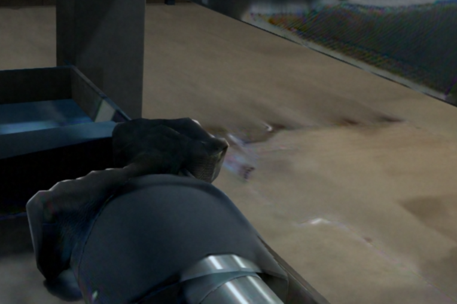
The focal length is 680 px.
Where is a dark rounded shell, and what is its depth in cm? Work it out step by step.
Pixel: (176, 220)
Endpoints: (72, 250), (250, 222)
Size in pixels = sqrt((250 - 72)**2 + (250 - 222)**2) = 180 px
Real size ~ 12.8 cm
Depth = focal length * real size / size in pixels = 680 * 12.8 / 180 = 48.4 cm
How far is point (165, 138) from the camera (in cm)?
57.5
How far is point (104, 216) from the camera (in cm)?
48.4
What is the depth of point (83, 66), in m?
0.891
